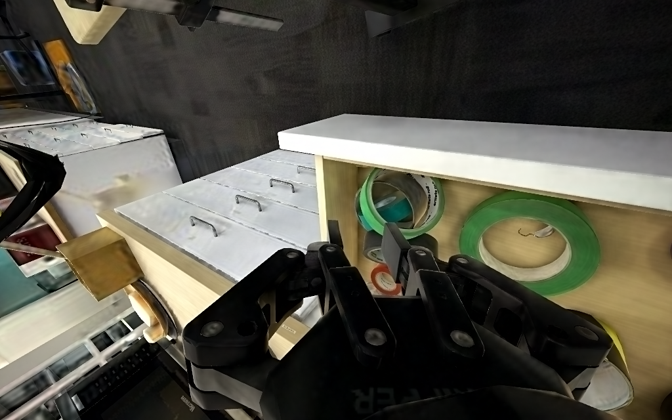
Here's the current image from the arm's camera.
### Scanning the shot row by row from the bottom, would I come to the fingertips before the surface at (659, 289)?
No.

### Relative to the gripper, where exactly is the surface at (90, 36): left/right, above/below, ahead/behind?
The fingertips need to go 30.9 centimetres to the left, 16.5 centimetres up and 24.1 centimetres forward.

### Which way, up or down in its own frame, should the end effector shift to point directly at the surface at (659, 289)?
In gripper coordinates, pointing straight at the surface at (659, 289) requires the gripper to move down.

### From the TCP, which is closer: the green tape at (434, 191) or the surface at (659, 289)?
The green tape at (434, 191) is the nearer one.

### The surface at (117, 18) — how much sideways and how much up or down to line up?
25.5 centimetres to the left and 17.7 centimetres up to line up with the surface at (117, 18).

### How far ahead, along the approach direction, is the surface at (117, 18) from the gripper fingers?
The surface at (117, 18) is 21.4 centimetres ahead.

